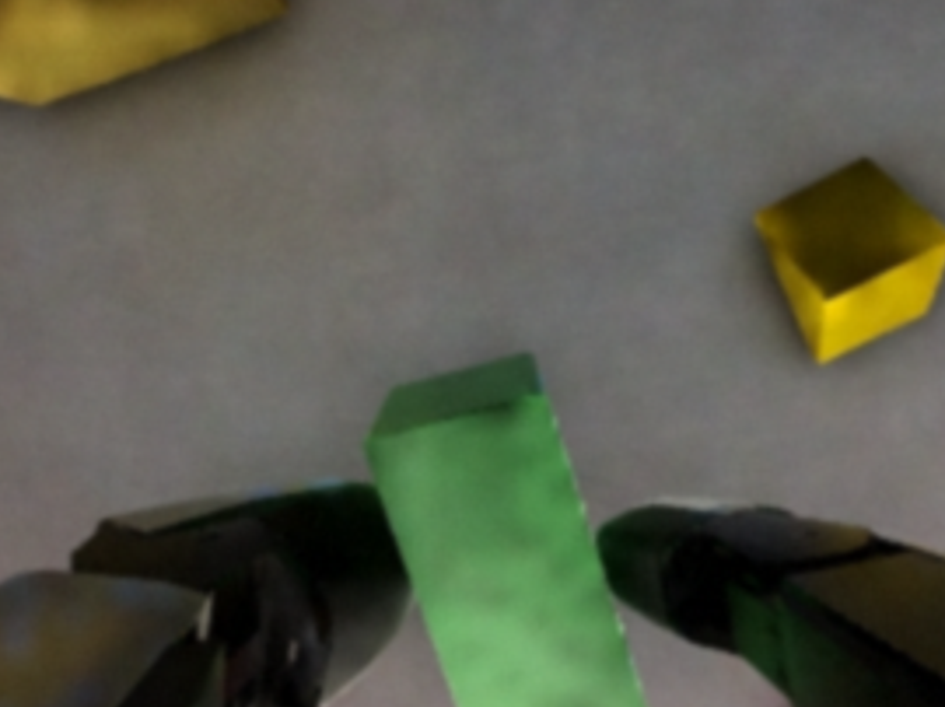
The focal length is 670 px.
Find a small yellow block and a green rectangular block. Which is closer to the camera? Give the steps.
Small yellow block: at (841, 267), depth ≈ 14.0 cm
Green rectangular block: at (470, 568), depth ≈ 9.7 cm
Depths: 9.7 < 14.0
Closer: green rectangular block
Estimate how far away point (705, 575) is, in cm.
9.3
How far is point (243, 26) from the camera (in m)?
0.143
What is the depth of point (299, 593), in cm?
8.3
